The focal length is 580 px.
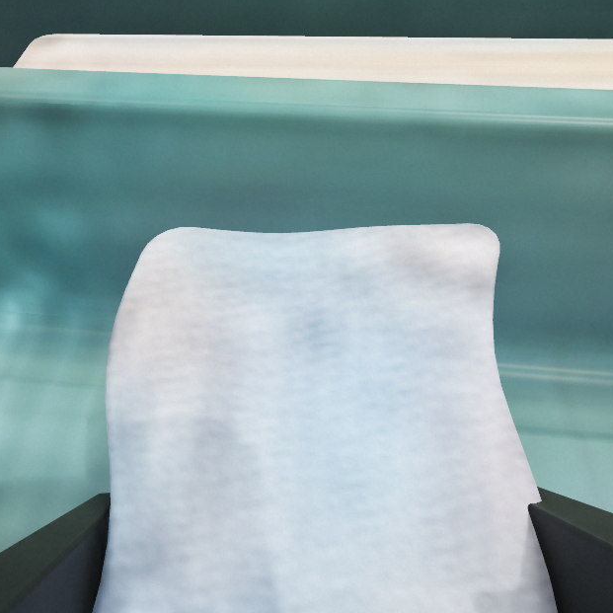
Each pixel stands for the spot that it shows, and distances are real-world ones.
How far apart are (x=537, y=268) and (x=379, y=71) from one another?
18.1cm

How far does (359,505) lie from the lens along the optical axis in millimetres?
87

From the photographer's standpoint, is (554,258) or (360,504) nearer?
(360,504)

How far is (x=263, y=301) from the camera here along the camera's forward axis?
10.4 centimetres

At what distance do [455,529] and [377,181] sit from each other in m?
0.080

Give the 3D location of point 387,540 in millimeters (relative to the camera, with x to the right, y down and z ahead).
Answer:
(12, 35, 85)

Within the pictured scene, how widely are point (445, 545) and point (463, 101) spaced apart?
0.092m

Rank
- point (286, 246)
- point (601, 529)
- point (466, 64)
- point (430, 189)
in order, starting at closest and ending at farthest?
point (601, 529), point (286, 246), point (430, 189), point (466, 64)

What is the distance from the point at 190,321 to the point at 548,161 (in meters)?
0.084

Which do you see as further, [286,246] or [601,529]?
[286,246]

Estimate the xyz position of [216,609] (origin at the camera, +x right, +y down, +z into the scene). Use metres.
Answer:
(-0.013, 0.044, 0.078)

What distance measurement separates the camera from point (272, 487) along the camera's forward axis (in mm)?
87

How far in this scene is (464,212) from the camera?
0.142m

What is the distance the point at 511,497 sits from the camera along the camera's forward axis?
0.294 ft

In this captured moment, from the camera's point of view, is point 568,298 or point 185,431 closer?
point 185,431

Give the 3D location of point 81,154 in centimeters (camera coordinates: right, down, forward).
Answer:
(-5.3, -3.5, 13.8)

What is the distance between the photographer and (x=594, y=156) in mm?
132

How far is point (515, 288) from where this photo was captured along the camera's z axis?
0.509ft

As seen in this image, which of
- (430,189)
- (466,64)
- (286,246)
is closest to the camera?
(286,246)

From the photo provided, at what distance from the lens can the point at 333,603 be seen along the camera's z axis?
8.0 centimetres

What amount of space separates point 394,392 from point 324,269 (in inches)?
1.03

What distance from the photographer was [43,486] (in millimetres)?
132

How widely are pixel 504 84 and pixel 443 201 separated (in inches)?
7.09
